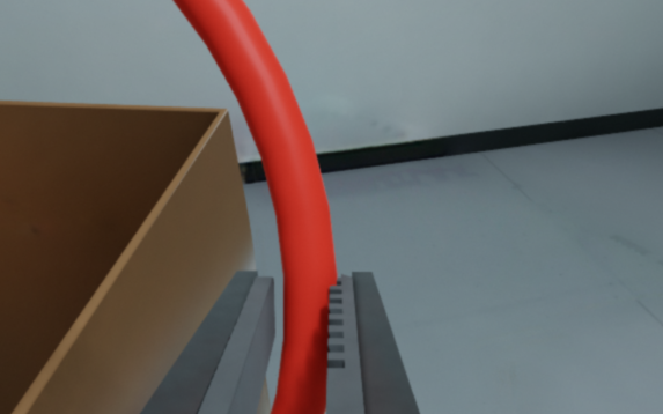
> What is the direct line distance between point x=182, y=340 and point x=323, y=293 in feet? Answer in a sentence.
I'd say 1.1 feet.
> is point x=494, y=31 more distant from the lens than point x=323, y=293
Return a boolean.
True
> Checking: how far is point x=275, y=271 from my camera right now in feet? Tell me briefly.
Around 5.1 feet.
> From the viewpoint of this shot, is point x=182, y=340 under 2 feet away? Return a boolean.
True
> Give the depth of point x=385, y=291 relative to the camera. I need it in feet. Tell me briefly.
4.8 feet.
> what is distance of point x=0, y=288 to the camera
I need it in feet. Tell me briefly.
About 2.1 feet from the camera.
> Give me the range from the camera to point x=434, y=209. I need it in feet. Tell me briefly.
Estimated at 5.9 feet.
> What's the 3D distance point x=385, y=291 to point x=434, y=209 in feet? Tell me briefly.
Around 1.5 feet.
